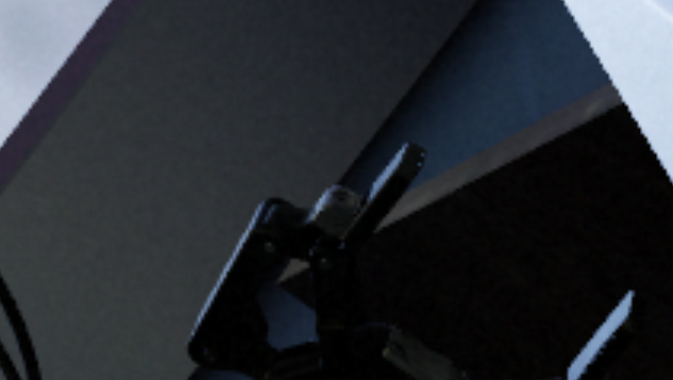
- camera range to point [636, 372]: 1.59 m
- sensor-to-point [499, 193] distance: 1.50 m
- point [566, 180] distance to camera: 1.45 m
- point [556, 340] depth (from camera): 1.61 m
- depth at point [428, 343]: 1.72 m
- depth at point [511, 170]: 1.47 m
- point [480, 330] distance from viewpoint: 1.66 m
